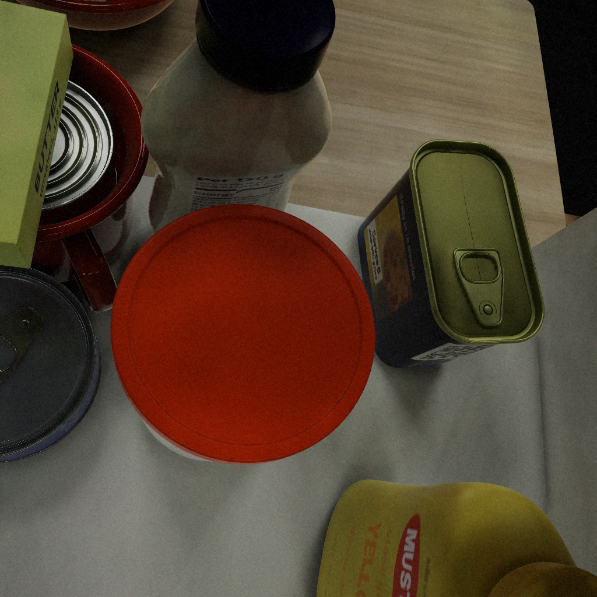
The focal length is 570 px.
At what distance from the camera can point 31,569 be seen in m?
0.25

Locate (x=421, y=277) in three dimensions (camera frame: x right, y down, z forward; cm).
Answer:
(5.7, -1.0, 26.5)

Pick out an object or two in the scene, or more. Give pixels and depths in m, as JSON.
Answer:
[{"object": "rectangular container", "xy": [424, 246], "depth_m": 0.256}, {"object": "flat can", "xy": [74, 414], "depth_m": 0.255}]

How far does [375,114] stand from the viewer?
0.42 metres

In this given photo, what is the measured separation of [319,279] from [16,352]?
0.14 m

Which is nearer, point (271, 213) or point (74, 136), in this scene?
point (271, 213)

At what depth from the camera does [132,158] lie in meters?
0.24

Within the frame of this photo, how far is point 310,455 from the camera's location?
0.977ft

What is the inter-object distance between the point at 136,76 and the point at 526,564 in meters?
0.36

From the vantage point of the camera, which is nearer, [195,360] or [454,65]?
[195,360]

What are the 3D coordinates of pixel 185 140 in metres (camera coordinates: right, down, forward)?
(-0.040, -0.055, 0.201)

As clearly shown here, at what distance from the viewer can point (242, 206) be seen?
8.01 inches

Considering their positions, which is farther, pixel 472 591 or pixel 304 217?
pixel 304 217

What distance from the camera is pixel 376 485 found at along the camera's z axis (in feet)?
0.87

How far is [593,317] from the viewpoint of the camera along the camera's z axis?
30.8cm

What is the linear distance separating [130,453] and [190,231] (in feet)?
0.44

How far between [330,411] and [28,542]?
163 mm

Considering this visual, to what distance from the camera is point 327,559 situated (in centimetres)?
26.7
